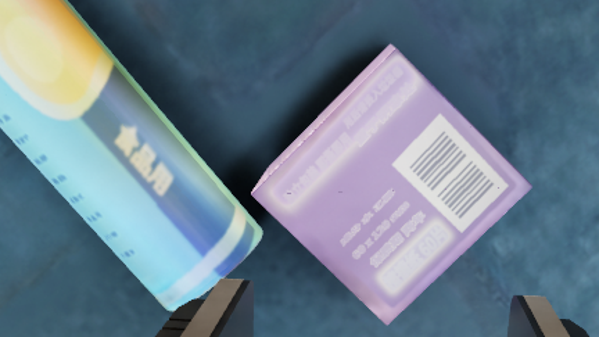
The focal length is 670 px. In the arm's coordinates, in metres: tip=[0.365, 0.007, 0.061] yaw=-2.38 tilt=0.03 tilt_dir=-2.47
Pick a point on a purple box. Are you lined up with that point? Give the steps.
Purple box: at (382, 189)
Spot straight below the gripper: (376, 225)
Gap right in the picture: about 0.001 m
Gap up in the picture: about 0.013 m
Picture right, in the arm's axes = (cos(yaw), sin(yaw)) = (cos(-2.38), sin(-2.38)) = (-0.724, -0.690)
Picture up, in the arm's axes = (-sin(yaw), cos(yaw)) = (0.690, -0.724)
Move = gap right * picture right + gap up * picture up = 0.001 * (-0.724, -0.690) + 0.013 * (0.690, -0.724) = (0.008, -0.010) m
Target = tip + move = (0.365, 0.007) + (0.008, -0.010) = (0.373, -0.003) m
Distance to move = sqrt(0.008^2 + (-0.010)^2) = 0.013 m
Lined up (within 0.02 m)? 0.013 < 0.02, so yes
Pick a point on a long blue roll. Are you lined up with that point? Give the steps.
Long blue roll: at (40, 83)
Spot straight below the gripper: (376, 225)
Gap right in the picture: about -0.110 m
Gap up in the picture: about 0.043 m
Picture right, in the arm's axes = (cos(yaw), sin(yaw)) = (cos(-2.38), sin(-2.38)) = (-0.724, -0.690)
Picture up, in the arm's axes = (-sin(yaw), cos(yaw)) = (0.690, -0.724)
Move = gap right * picture right + gap up * picture up = -0.110 * (-0.724, -0.690) + 0.043 * (0.690, -0.724) = (0.109, 0.045) m
Target = tip + move = (0.365, 0.007) + (0.109, 0.045) = (0.474, 0.052) m
Distance to move = sqrt(0.109^2 + 0.045^2) = 0.118 m
Lined up (within 0.02 m)? 0.118 >= 0.02, so no
